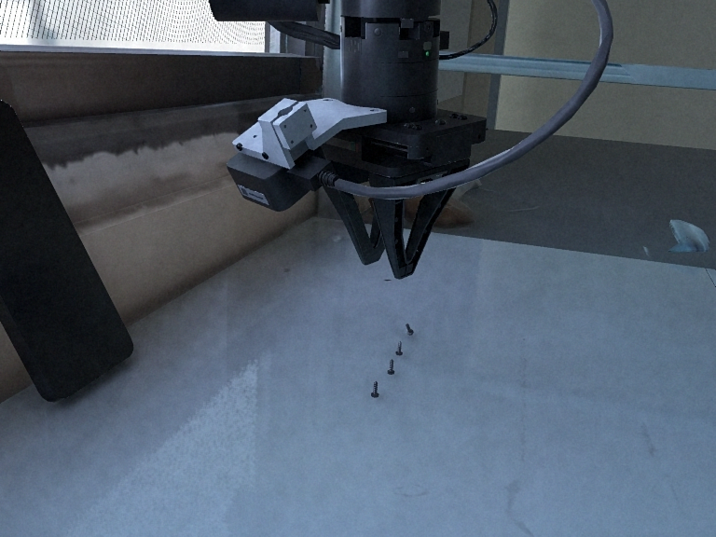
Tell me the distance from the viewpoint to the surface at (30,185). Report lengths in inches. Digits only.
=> 15.7
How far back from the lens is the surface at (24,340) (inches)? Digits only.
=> 14.2
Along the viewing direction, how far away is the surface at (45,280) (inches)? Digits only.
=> 15.2
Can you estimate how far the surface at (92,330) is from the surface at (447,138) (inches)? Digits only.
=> 8.7
